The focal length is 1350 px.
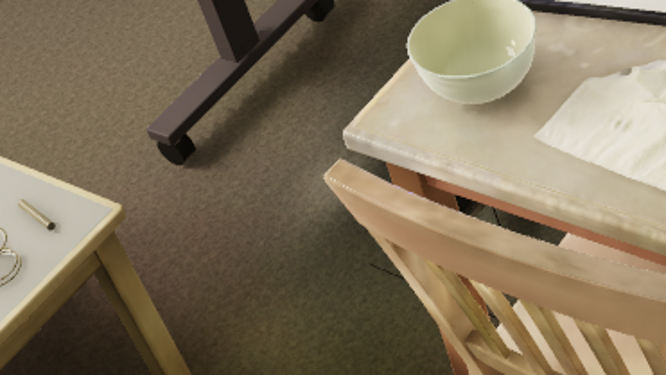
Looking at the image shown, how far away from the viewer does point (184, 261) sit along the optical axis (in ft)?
8.634

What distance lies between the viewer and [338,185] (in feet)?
4.390

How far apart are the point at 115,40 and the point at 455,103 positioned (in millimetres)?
1798

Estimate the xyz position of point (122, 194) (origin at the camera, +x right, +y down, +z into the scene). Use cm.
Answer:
(-43.7, 1.5, 282.3)

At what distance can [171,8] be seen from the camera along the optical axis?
327.5 cm

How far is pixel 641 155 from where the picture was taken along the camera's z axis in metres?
1.436

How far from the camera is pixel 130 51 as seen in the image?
3190mm

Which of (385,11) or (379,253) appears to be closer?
(379,253)

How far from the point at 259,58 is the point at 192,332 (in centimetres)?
69.5

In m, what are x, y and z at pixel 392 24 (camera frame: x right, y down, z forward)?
(0.132, -0.365, 3.002)

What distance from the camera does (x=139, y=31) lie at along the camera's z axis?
127.53 inches

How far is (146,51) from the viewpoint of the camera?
3173 millimetres

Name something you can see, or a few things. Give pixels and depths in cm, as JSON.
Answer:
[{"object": "light green bowl", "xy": [481, 43], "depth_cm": 162.0}, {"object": "chair", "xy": [595, 332], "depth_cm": 128.9}]

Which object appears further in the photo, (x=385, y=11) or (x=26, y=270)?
(x=385, y=11)

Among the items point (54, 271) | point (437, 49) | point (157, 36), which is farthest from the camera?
point (157, 36)

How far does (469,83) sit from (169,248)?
4.197 feet

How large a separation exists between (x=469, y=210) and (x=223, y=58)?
2.518 feet

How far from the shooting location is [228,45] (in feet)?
9.330
